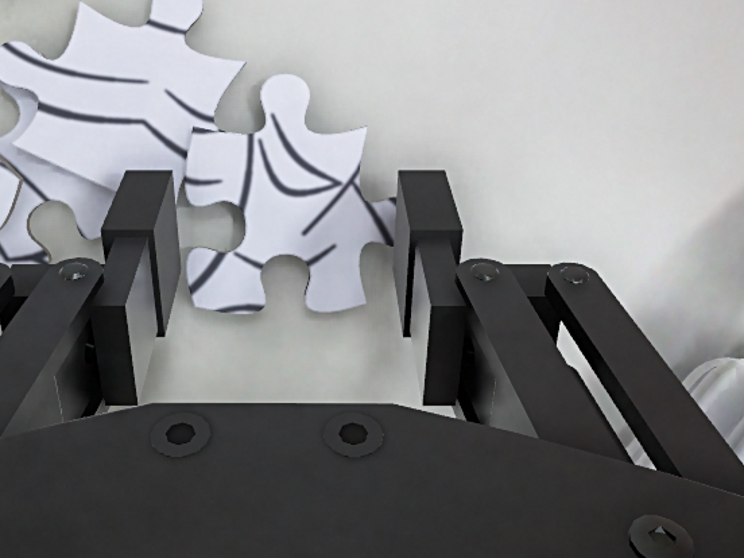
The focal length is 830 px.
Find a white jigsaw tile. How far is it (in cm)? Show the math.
Position in the image: (290, 162)
Edge pixels: (186, 195), (360, 192)
Span in the image = sqrt((360 - 186)^2 + (195 - 192)^2) = 174 px
Actual span: about 2.8 cm
Distance = focal length * actual span / span in the image = 830 * 2.8 / 174 = 13.4 cm
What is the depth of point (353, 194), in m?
0.133
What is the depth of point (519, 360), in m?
0.085
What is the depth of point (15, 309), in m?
0.101
